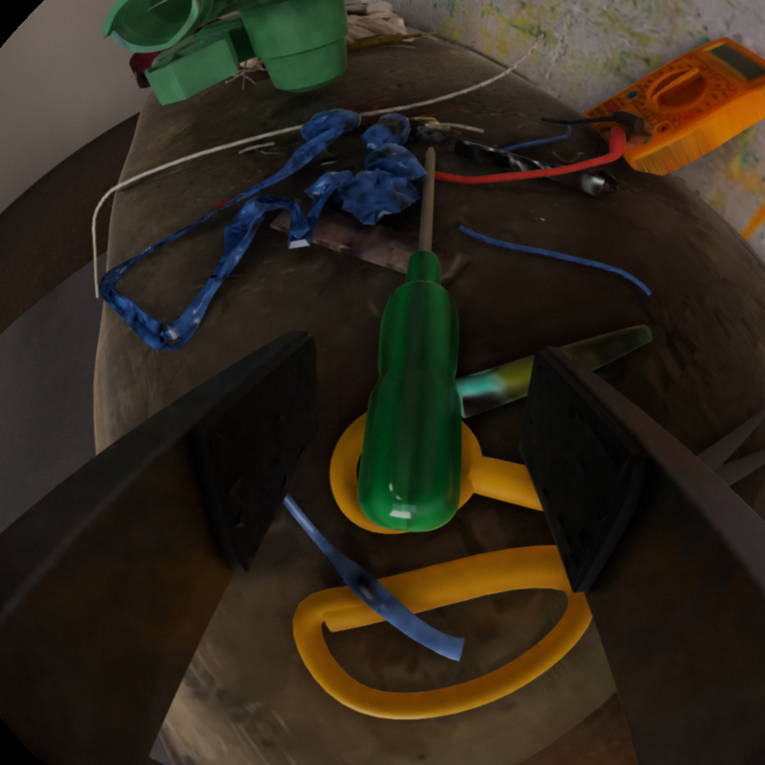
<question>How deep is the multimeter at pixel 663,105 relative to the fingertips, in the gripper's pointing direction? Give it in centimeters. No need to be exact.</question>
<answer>10 cm</answer>
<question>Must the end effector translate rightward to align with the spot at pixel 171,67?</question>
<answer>no</answer>
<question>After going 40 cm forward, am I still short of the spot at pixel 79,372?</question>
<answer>no</answer>
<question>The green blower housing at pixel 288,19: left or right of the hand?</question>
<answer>left</answer>
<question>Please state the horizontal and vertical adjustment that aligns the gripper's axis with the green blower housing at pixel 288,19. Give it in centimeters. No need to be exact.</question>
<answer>left 8 cm, then up 18 cm</answer>
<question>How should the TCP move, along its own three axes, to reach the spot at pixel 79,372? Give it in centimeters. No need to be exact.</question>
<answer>left 33 cm, then down 5 cm, then forward 15 cm</answer>
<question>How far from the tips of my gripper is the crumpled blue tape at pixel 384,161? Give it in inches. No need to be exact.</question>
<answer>4 in</answer>
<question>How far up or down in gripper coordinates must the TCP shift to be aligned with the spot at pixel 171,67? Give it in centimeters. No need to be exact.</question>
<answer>up 16 cm</answer>
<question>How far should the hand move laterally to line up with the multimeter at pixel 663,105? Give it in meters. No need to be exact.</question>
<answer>right 0.13 m</answer>
